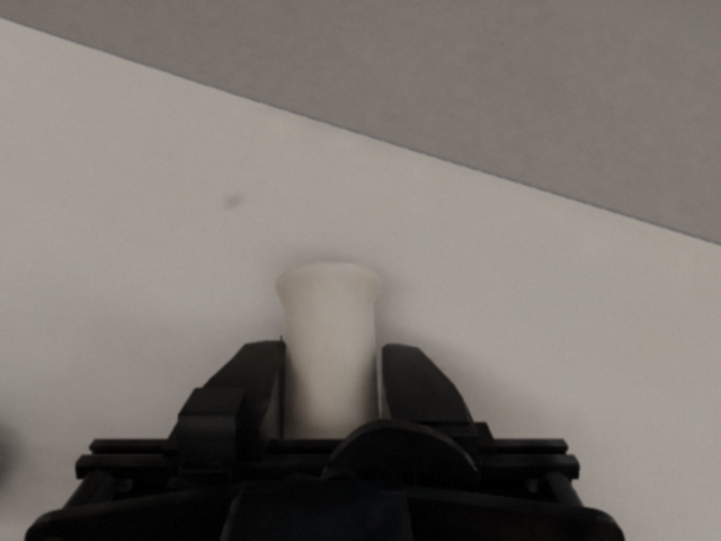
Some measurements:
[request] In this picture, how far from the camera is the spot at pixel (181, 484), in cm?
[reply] Approximately 10.7 cm.
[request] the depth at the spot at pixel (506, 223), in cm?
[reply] Approximately 21.2 cm.
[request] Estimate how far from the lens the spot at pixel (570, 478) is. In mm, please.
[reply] 117 mm, roughly.
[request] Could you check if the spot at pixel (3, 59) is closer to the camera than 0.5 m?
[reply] yes
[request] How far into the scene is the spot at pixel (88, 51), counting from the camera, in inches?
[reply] Roughly 9.7 in.
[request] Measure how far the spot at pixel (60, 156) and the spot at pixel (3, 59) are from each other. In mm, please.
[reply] approx 58 mm
